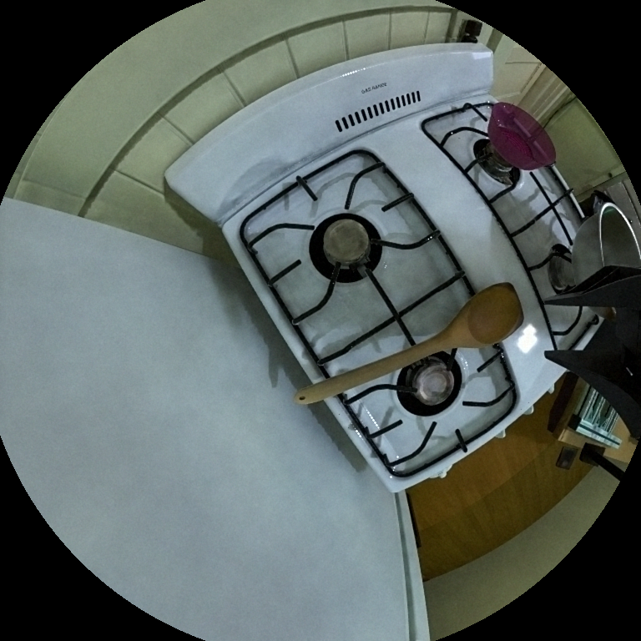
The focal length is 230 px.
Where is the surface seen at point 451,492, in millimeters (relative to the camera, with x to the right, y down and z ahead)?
(938, 1230, 1168)

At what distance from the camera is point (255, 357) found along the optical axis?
320mm

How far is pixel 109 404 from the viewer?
0.098 m

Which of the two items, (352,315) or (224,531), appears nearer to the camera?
(224,531)

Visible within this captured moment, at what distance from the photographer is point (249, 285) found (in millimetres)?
472

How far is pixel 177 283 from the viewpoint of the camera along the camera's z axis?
24.3cm

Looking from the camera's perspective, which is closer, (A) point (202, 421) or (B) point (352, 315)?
(A) point (202, 421)

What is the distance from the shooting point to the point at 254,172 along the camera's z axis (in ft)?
0.856

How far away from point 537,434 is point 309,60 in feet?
7.164

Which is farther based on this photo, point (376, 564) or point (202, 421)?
point (376, 564)

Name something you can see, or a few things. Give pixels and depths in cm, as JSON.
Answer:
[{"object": "burner grate", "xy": [427, 239], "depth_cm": 24.4}, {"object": "wooden spoon", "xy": [476, 320], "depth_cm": 23.5}, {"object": "pink bowl", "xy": [521, 148], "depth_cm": 20.2}]

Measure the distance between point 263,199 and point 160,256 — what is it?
0.164 meters

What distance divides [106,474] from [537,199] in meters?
0.615

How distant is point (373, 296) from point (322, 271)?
105 millimetres

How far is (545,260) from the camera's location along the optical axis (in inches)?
8.45

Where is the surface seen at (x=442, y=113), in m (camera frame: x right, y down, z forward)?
(0.206, -0.349, 0.247)

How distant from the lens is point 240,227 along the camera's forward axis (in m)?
0.307

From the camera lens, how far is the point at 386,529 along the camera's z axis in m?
0.285
